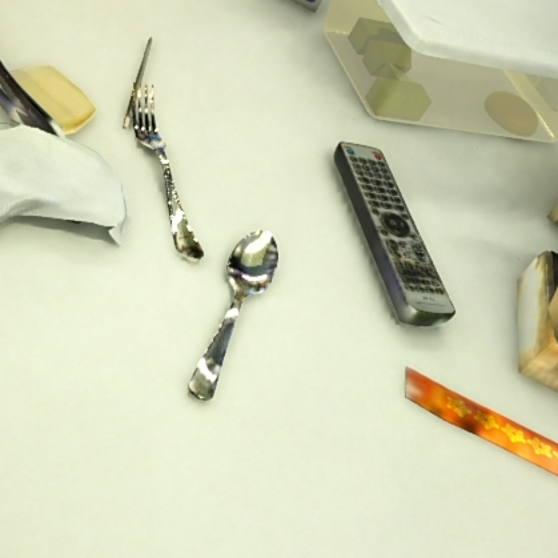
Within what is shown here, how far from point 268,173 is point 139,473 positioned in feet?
1.134

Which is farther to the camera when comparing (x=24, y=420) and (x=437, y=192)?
(x=437, y=192)

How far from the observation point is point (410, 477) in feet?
2.294

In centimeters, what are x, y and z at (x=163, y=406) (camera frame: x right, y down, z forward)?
(-7.7, 8.4, 64.2)

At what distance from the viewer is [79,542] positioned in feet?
1.814

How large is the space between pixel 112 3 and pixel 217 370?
434 mm

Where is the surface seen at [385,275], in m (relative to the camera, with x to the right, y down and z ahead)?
(0.089, -0.003, 0.819)

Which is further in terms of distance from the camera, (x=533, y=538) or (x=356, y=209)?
(x=356, y=209)

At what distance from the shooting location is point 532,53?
0.974 m

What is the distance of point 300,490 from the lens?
2.125ft

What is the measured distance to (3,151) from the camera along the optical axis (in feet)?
2.215

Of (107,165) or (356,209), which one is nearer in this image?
(107,165)

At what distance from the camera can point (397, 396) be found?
74.8 cm

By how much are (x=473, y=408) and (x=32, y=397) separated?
349 millimetres

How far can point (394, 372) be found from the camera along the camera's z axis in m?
0.764

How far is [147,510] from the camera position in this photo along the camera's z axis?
0.586 metres

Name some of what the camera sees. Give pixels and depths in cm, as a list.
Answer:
- remote (426,288): 81.2 cm
- white paper (31,169): 67.9 cm

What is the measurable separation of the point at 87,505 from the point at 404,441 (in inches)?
9.95
